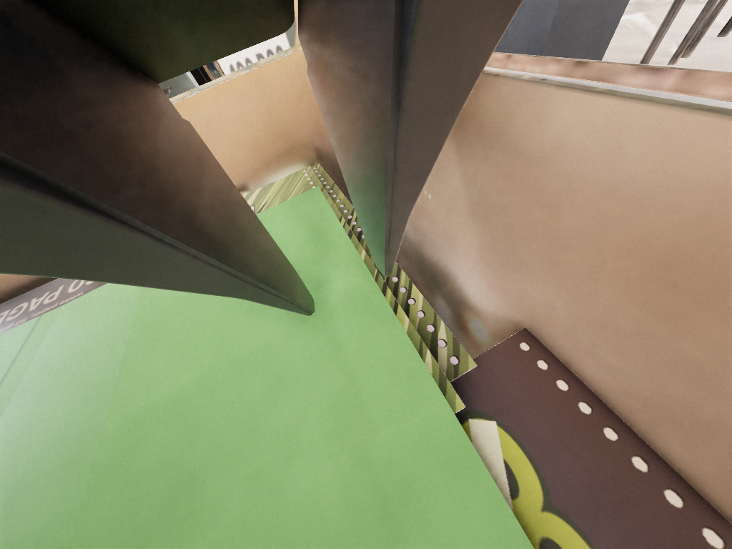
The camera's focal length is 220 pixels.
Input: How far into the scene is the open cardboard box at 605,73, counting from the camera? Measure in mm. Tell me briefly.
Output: 42 mm.
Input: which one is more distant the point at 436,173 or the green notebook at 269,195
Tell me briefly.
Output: The more distant is the green notebook at 269,195.
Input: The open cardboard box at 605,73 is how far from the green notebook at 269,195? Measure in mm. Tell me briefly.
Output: approx 185 mm
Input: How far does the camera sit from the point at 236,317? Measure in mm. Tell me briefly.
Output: About 113 mm from the camera.
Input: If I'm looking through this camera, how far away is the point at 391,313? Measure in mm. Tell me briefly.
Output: That's 96 mm.
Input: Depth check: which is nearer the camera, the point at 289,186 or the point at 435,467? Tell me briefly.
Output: The point at 435,467, it seems.
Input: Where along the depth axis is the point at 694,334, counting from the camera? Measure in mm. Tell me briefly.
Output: The depth is 45 mm.
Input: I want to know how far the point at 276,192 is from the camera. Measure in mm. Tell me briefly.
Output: 179 mm.
